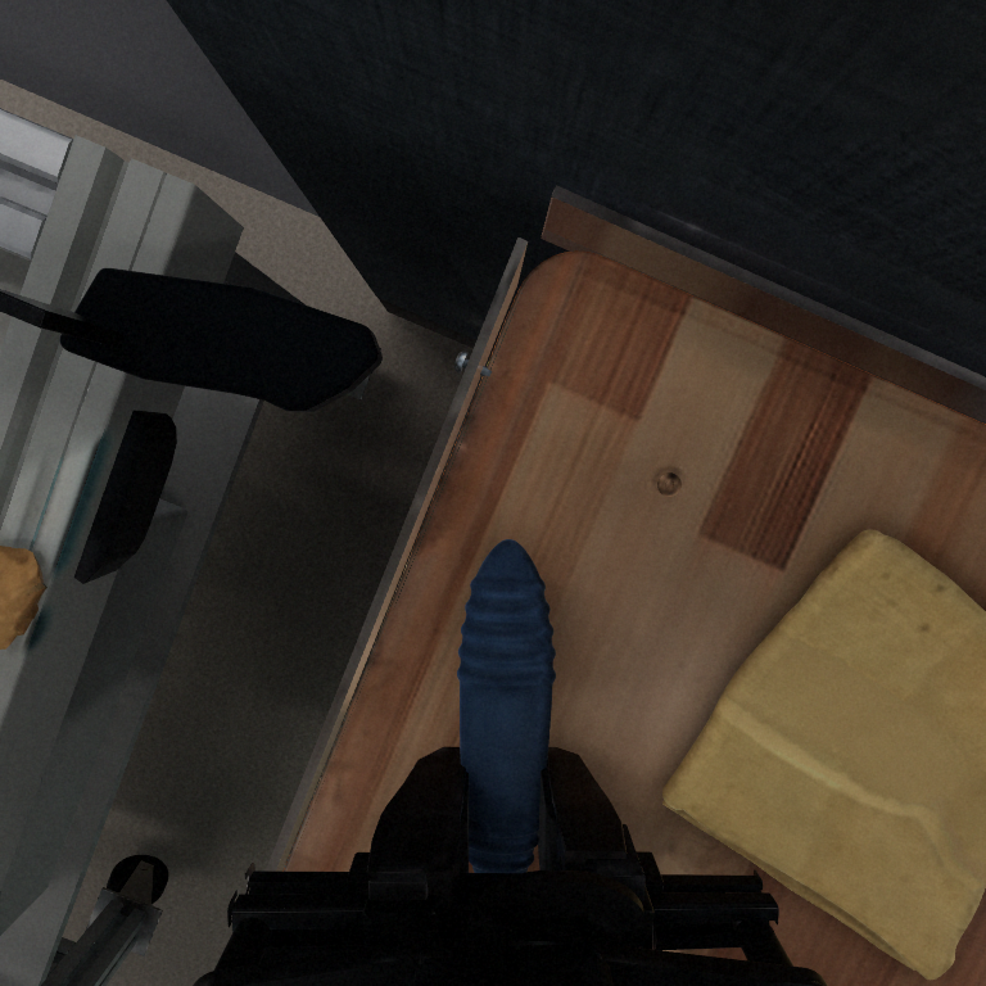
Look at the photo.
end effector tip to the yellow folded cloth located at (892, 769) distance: 12.2cm.
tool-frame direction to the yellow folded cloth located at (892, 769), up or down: Down.
